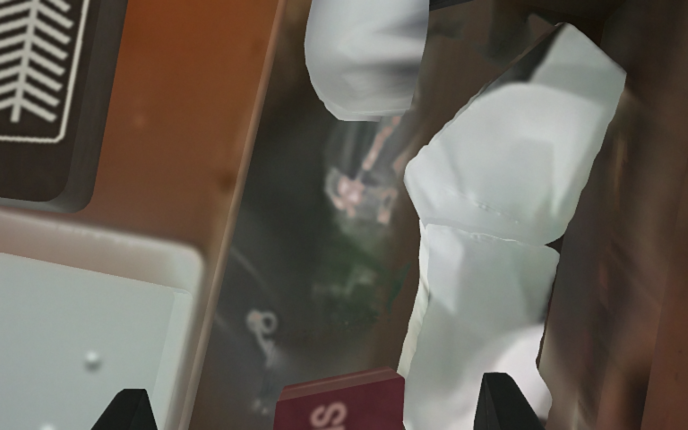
**Question:** Would you say the tissue @ column 518, row 133 lies more than 20 centimeters from where the camera is? Answer yes or no.
**Answer:** yes

**Question:** point column 112, row 337 or point column 647, row 200 nearer to camera
**Answer:** point column 112, row 337

**Question:** Depth to point column 258, row 331, please. Use cm.
**Answer:** approximately 33.4 centimeters

**Question:** Under 20 centimeters from the camera, point column 430, row 107? Answer yes or no.
**Answer:** no

**Question:** Please compute the straight-line distance between the tissue @ column 518, row 133 and point column 258, row 331. Use cm.
**Answer:** approximately 13.0 centimeters

**Question:** Let me know the depth of point column 130, row 358. Use cm.
**Answer:** approximately 18.2 centimeters

**Question:** Can you measure point column 640, row 154 to point column 430, row 107 in cm?
**Answer:** approximately 10.1 centimeters

**Question:** Please tell me the depth of point column 640, row 154 as seen from the camera. Use cm.
**Answer:** approximately 27.3 centimeters

